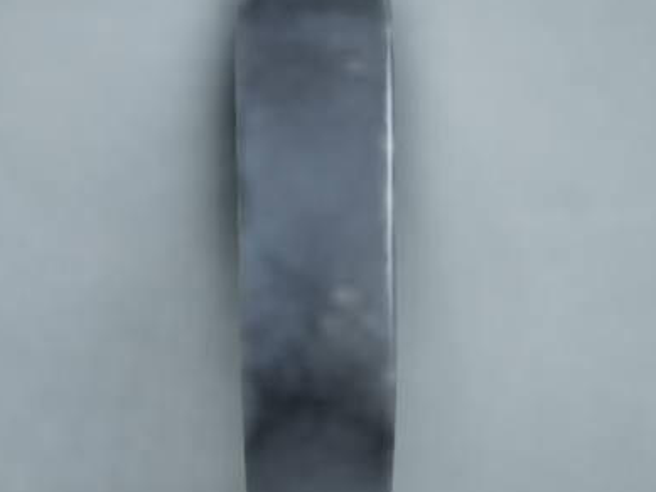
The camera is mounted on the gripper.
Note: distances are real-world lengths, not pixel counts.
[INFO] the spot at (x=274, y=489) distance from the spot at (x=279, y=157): 4.7 cm
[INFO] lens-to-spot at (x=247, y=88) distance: 13.7 cm
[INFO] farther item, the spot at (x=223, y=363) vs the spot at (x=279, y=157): the spot at (x=223, y=363)
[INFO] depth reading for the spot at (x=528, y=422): 17.4 cm
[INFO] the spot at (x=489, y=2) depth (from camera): 14.1 cm
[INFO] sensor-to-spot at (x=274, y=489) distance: 14.2 cm
